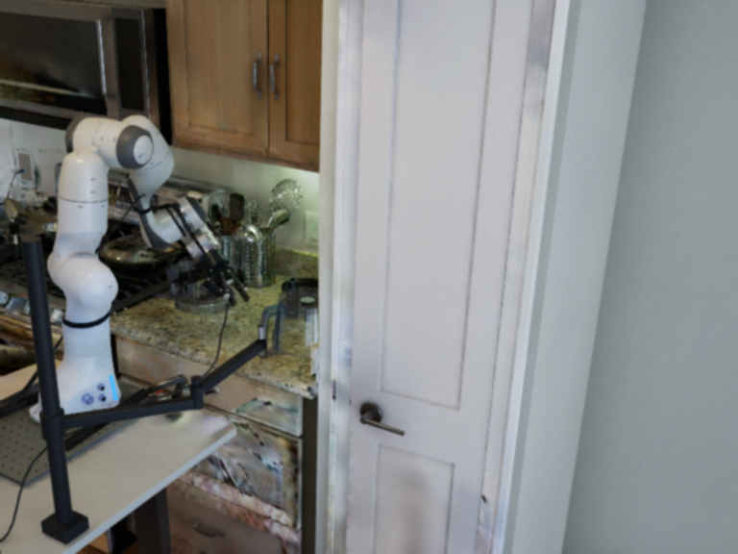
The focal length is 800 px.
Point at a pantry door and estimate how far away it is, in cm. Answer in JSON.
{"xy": [443, 135], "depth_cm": 172.3}
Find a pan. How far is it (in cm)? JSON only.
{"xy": [141, 271], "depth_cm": 268.1}
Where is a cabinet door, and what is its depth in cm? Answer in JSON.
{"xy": [207, 106], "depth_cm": 242.6}
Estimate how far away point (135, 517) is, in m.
2.07
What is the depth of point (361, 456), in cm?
208.1
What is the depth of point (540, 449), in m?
2.03
